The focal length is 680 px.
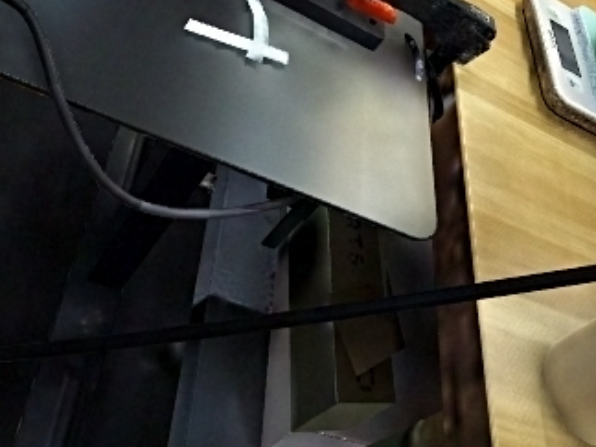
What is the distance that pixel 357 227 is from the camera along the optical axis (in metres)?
0.929

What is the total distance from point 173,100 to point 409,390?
72.3 centimetres

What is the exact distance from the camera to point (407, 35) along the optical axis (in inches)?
19.20

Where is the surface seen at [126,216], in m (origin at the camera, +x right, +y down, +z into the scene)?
(-0.210, -0.009, 0.840)

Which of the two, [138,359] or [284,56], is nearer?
[284,56]

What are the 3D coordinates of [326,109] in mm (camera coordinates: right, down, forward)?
(17, -68, 404)

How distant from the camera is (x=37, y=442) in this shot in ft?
2.734

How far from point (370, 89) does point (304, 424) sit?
507mm

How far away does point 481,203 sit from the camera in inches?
17.04

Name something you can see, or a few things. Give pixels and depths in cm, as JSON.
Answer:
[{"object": "white kitchen scale", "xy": [561, 70], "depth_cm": 54.6}, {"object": "white cup", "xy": [595, 370], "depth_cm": 34.6}]

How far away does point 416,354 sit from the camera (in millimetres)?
1008

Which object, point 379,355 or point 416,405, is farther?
point 416,405

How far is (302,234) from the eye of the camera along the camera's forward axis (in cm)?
96.0

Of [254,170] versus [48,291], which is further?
[48,291]

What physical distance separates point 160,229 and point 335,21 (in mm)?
469

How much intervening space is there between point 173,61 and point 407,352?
732mm

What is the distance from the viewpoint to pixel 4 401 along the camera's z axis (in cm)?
92.2

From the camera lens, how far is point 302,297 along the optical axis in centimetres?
91.1
